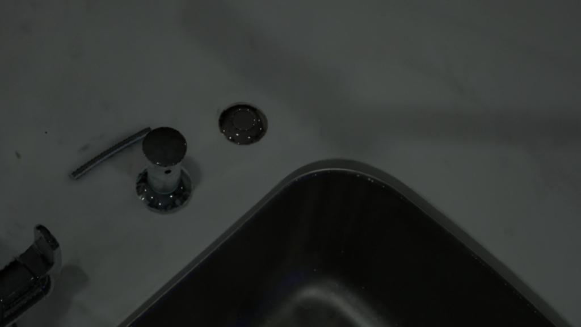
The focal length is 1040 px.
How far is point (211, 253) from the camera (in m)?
0.953
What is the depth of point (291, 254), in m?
1.139
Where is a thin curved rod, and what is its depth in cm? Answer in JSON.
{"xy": [116, 146], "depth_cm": 96.4}
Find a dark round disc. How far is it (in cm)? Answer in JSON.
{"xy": [249, 120], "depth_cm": 99.2}
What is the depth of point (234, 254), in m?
0.999
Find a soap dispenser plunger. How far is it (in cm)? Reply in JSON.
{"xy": [165, 160], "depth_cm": 88.1}
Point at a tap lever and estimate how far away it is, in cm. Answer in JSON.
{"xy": [50, 255], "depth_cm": 80.8}
